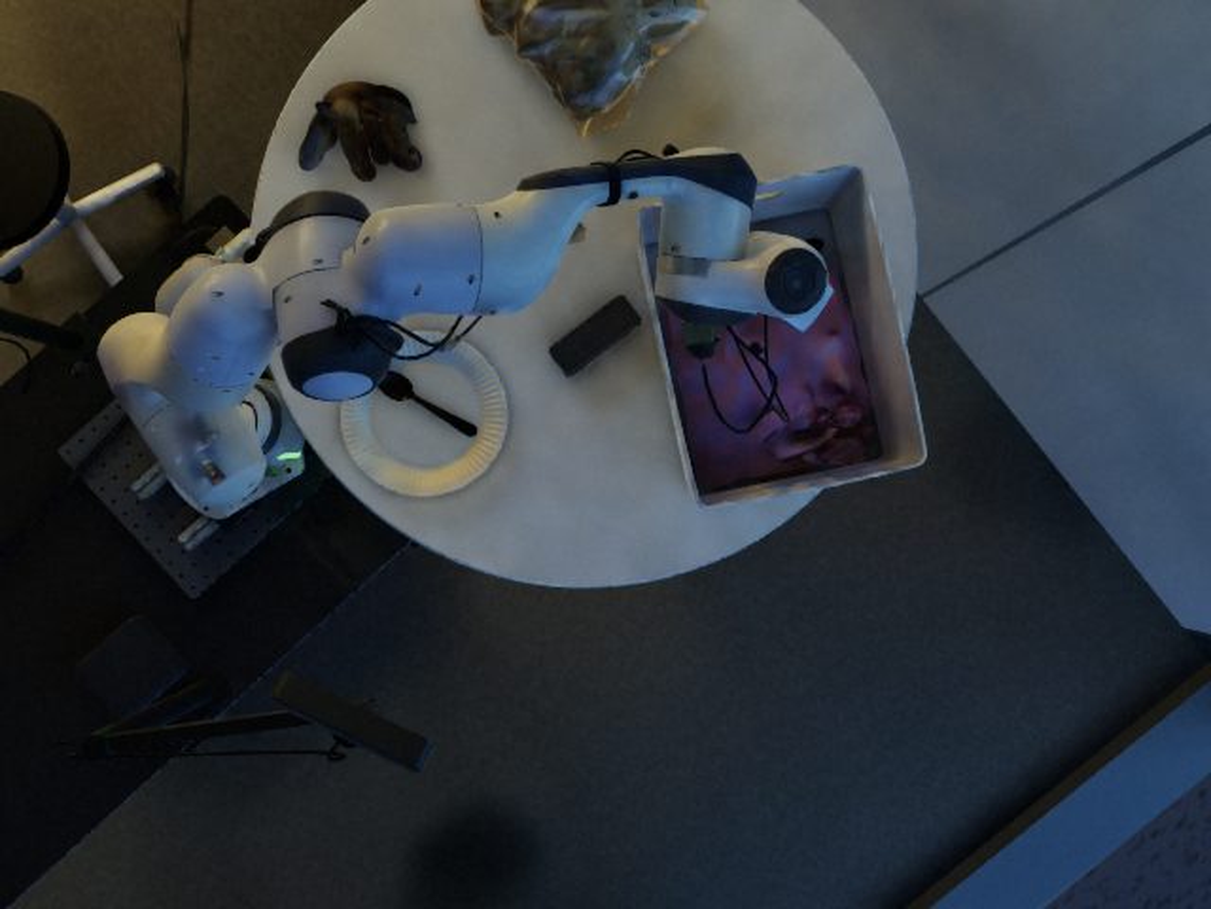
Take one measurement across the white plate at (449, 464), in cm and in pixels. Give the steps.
Real size ≈ 22.5 cm
Edge pixels: (344, 444), (506, 404)
Apparent size = √((506 − 344)² + (444 − 404)²) = 167 px
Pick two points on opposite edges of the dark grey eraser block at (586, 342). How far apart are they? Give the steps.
Real size ≈ 12.9 cm
Edge pixels: (557, 365), (633, 307)
Apparent size = √((633 − 557)² + (365 − 307)²) = 96 px
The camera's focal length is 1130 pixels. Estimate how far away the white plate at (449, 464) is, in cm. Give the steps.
Depth = focal length × real size / apparent size = 1130 × 22.5 / 167 = 152.2 cm
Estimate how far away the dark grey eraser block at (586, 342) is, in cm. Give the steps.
Depth = focal length × real size / apparent size = 1130 × 12.9 / 96 = 151.8 cm
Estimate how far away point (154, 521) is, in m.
1.719
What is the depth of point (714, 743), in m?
2.619
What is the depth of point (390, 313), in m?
1.108
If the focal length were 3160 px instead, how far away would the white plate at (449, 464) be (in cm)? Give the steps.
Depth = focal length × real size / apparent size = 3160 × 22.5 / 167 = 425.7 cm
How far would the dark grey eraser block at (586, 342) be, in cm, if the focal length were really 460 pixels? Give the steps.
Depth = focal length × real size / apparent size = 460 × 12.9 / 96 = 61.8 cm
